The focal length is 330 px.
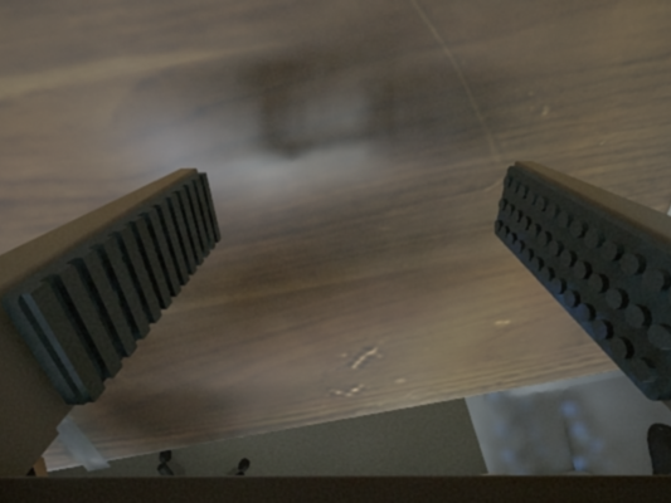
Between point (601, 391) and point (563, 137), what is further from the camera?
point (601, 391)

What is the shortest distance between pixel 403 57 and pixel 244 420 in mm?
222

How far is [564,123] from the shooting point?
139 millimetres

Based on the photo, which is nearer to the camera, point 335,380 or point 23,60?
point 23,60

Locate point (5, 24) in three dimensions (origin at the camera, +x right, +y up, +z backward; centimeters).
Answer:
(-11.3, 7.8, -11.5)

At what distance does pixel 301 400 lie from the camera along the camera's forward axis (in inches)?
8.21

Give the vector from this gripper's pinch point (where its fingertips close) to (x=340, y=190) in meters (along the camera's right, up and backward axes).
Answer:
(-0.003, 0.009, -0.049)

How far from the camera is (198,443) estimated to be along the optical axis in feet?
0.728

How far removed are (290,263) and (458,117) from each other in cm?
10.1

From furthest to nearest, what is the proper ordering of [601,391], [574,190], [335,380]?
[601,391] → [335,380] → [574,190]

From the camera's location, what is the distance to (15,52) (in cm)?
11.9

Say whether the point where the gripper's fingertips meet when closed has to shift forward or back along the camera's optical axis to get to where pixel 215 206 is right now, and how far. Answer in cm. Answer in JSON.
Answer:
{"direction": "forward", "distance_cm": 4.9}

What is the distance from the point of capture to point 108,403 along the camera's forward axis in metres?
0.200

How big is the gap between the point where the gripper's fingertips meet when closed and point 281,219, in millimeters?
62

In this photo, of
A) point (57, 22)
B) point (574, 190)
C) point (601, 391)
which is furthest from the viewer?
point (601, 391)

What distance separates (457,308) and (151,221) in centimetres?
16.3

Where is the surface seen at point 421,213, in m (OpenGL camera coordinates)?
(0.041, 0.018, -0.155)

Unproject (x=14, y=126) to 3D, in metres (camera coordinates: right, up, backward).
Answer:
(-0.124, 0.048, -0.130)

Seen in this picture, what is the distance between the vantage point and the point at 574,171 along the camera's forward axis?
0.149 m

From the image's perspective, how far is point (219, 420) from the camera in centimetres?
21.3

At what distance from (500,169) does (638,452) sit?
0.469 meters

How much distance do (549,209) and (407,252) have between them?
0.332 feet

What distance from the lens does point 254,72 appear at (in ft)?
0.410

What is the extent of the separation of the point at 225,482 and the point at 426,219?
0.150m

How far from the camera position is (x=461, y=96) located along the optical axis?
0.132 m

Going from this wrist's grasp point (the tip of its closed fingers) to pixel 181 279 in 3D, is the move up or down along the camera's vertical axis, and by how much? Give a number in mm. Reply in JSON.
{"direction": "down", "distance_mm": 25}

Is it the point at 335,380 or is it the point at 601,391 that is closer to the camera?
the point at 335,380
